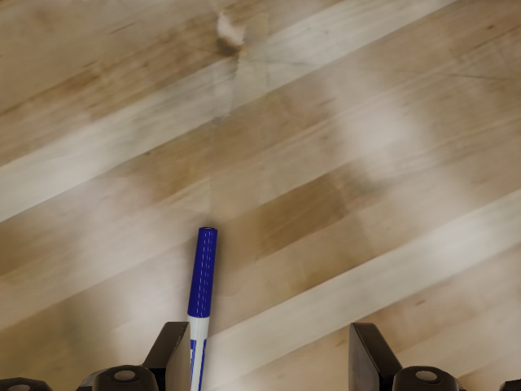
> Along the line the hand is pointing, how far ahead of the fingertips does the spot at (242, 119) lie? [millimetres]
139 mm.
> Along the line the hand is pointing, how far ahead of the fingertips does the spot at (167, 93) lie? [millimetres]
140 mm.
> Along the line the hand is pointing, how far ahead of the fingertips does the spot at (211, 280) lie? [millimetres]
124 mm.
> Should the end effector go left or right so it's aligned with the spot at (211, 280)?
Left.
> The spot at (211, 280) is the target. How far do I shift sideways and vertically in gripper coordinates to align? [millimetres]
29 mm to the left; 10 mm down.
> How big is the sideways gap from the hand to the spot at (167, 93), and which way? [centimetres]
5.3 cm to the left.
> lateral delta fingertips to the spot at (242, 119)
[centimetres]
1.3 cm to the left.
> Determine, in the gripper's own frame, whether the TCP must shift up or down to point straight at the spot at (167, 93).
Up.
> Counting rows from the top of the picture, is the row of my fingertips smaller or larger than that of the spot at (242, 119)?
Larger.
